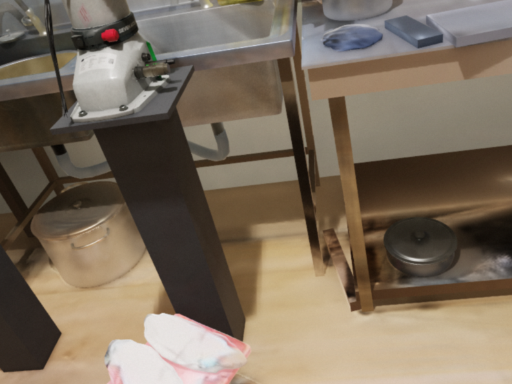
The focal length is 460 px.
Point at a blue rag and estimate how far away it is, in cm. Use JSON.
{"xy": [346, 37], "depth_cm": 95.4}
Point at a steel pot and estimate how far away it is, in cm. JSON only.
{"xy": [106, 247], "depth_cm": 159.1}
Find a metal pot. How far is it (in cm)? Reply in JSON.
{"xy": [354, 2], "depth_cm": 103.8}
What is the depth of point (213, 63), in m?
1.086
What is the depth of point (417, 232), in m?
1.373
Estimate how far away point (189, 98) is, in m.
1.227
